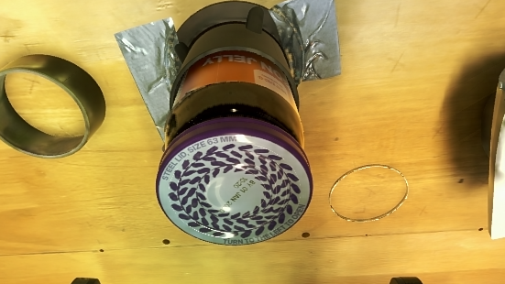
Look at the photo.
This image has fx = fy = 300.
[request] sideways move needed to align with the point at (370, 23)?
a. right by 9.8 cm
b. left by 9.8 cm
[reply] a.
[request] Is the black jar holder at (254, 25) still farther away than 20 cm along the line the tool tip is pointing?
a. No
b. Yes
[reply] a.
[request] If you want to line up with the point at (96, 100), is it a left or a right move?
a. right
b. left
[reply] b.
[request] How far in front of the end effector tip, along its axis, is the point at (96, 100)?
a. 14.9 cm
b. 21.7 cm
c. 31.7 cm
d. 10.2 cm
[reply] a.
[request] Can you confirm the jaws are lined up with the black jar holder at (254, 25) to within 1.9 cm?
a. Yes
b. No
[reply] b.
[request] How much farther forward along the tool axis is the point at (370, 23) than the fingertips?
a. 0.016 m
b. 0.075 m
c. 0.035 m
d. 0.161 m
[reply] d.
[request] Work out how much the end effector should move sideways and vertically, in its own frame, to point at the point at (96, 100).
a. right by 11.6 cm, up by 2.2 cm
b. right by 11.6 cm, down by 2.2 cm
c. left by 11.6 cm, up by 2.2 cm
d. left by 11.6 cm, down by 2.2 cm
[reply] d.
